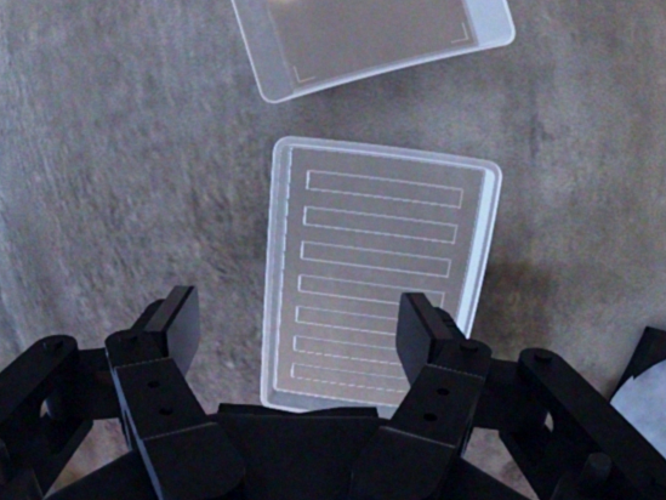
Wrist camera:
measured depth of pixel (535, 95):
34.0cm
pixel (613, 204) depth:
35.9cm
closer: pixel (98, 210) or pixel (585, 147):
Pixel (585, 147)
